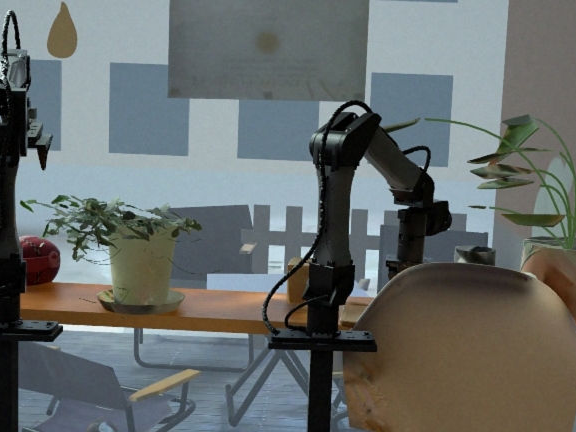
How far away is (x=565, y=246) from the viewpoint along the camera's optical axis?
84.45 inches

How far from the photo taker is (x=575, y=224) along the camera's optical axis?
2108 mm

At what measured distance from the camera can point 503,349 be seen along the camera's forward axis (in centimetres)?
180.8

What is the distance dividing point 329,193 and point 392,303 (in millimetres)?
280

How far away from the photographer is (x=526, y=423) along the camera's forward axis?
187.5 cm

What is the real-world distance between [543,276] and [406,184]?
0.443 metres

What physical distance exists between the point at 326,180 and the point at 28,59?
0.667m

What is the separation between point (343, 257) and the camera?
68.22 inches

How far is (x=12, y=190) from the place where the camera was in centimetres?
168.4

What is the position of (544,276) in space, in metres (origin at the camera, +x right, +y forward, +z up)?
(0.585, 2.034, -0.138)

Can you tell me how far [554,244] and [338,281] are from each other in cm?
69.5

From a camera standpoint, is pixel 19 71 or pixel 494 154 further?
pixel 494 154

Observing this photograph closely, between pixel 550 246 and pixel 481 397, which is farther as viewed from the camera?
pixel 550 246

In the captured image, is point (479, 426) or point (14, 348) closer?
point (14, 348)

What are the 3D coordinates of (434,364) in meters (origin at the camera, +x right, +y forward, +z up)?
(0.302, 1.843, -0.306)

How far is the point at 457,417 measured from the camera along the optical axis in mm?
1872

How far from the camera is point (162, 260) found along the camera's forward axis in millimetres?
1956
